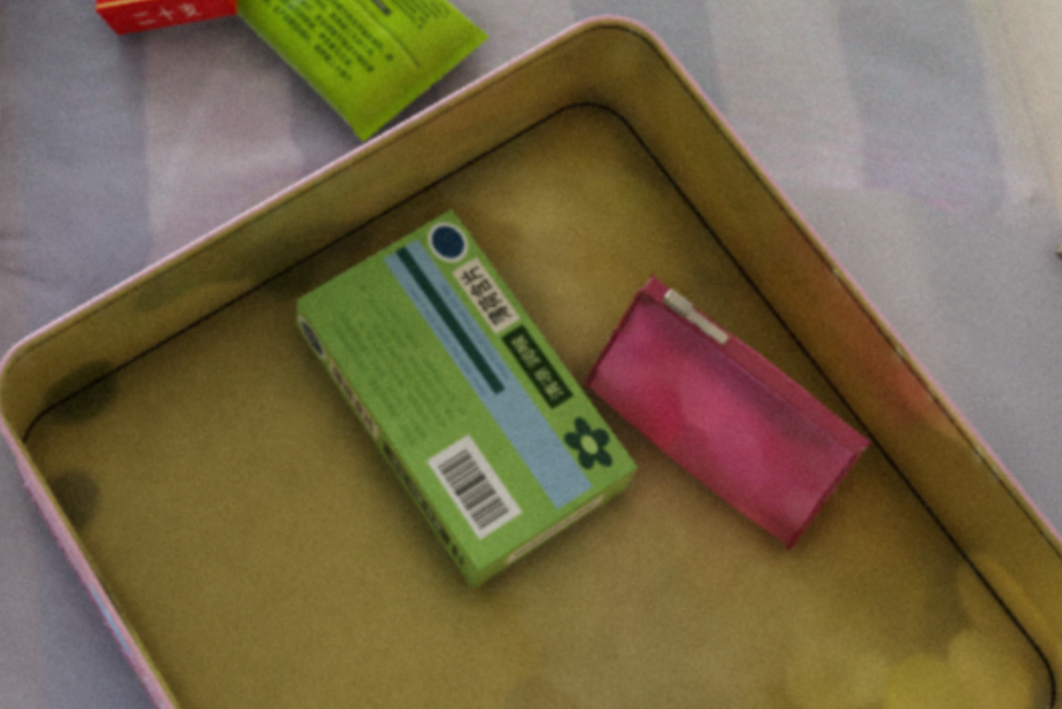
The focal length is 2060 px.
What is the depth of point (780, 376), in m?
0.71
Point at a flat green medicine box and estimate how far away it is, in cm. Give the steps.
Location: (517, 445)
Edge pixels: (372, 256), (558, 532)
Size in pixels = √((558 - 372)² + (532 - 256)²) = 333 px
True size ≈ 12.1 cm
Distance = focal length · true size / size in pixels = 2060 · 12.1 / 333 = 74.9 cm
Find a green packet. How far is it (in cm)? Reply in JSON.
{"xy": [386, 31], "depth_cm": 81.7}
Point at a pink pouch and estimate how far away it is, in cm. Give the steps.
Location: (725, 404)
Edge pixels: (615, 328), (830, 496)
Size in pixels = √((830 - 615)² + (496 - 328)²) = 273 px
True size ≈ 9.5 cm
Distance = focal length · true size / size in pixels = 2060 · 9.5 / 273 = 71.7 cm
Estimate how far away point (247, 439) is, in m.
0.75
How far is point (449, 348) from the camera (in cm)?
75.0
